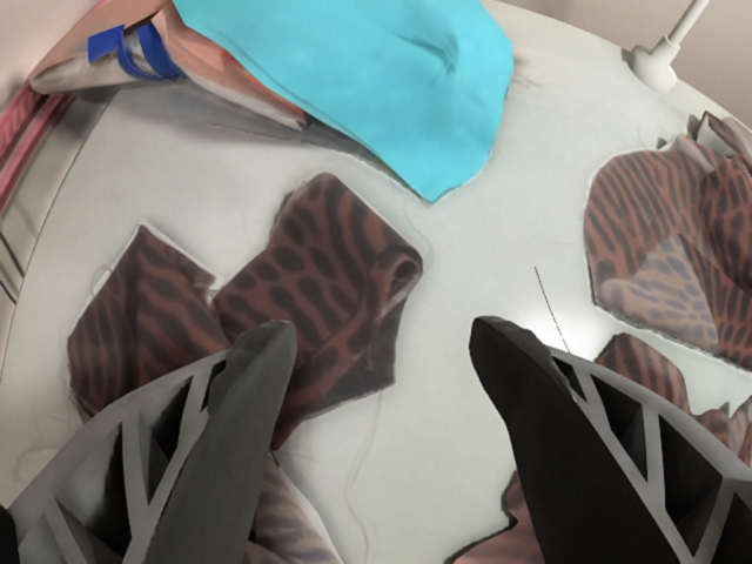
In the wrist camera view, aligning the jaws with point <400, 167> takes a move of 8 mm right and 27 mm up.
The gap from the gripper tips to point <382, 277> is around 60 mm.
Expressed in the hand's own frame, the displacement to point <631, 217> is 131 mm right, 12 mm up and 86 mm forward.
